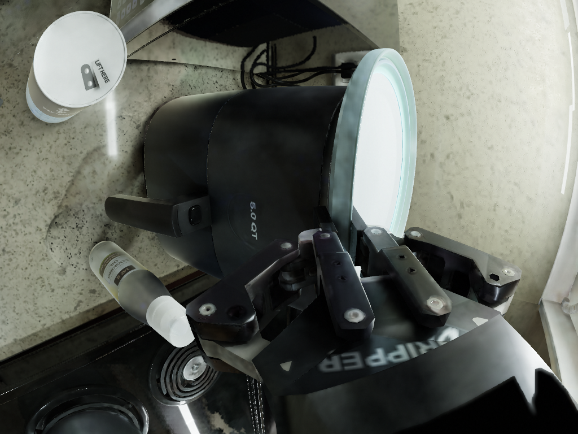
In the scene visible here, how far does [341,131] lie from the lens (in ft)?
0.465

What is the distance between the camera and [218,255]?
12.01 inches

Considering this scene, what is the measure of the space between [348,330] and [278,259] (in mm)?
49

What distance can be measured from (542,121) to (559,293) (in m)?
0.287

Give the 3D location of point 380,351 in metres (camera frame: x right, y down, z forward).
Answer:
(0.024, 0.036, 0.067)

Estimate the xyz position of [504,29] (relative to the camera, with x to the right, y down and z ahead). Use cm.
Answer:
(32.7, -28.4, 26.9)

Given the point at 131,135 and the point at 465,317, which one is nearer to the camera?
the point at 465,317

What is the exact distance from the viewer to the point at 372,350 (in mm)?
68

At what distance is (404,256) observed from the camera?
0.321 feet

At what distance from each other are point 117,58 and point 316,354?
260mm

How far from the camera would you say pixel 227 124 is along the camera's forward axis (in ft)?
0.844

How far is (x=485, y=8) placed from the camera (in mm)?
274

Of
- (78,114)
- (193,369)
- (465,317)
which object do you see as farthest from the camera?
(193,369)

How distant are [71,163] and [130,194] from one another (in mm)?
100

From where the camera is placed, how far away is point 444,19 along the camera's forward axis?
1.051 feet

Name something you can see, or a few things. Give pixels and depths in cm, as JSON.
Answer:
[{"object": "air fryer", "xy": [190, 130], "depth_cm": 28.5}, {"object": "salt canister", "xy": [73, 82], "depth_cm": 16.0}, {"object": "spray bottle", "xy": [125, 274], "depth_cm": 25.6}, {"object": "round lid", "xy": [376, 103], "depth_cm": 21.1}]

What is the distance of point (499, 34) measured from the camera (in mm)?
277

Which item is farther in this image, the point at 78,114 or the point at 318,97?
the point at 78,114
